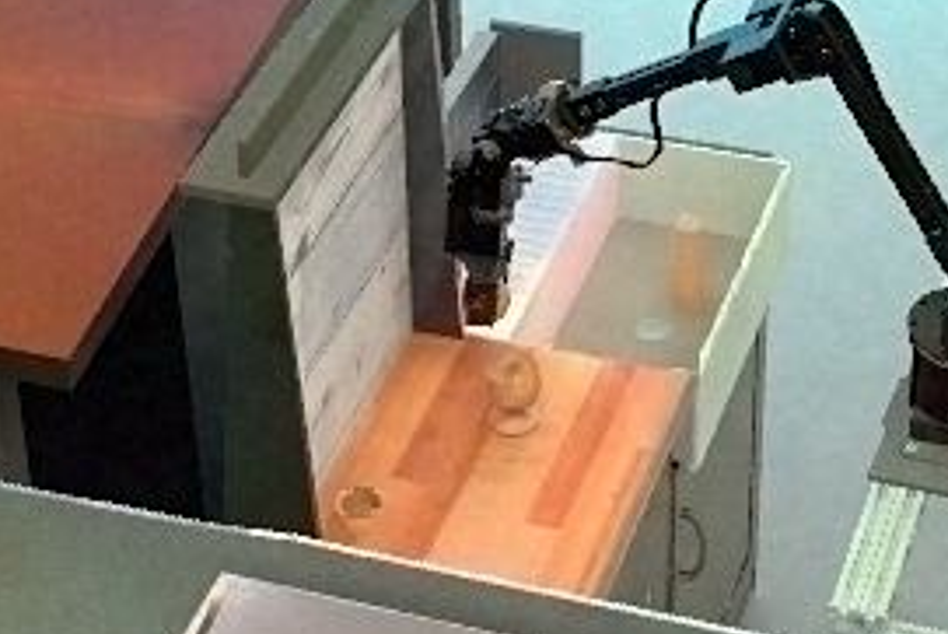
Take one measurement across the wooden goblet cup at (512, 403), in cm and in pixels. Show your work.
True size ≈ 7.0 cm
Endpoints: (512, 351), (512, 436)
Size in pixels = 436 − 351 = 85 px
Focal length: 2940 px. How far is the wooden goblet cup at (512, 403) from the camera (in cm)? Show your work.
Distance from the camera = focal length × true size / size in pixels = 2940 × 7.0 / 85 = 242.1 cm
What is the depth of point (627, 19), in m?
4.002
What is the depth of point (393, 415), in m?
2.448
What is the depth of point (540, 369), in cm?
248.9
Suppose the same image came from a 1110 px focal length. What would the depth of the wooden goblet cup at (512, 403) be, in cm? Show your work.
Distance from the camera = focal length × true size / size in pixels = 1110 × 7.0 / 85 = 91.4 cm
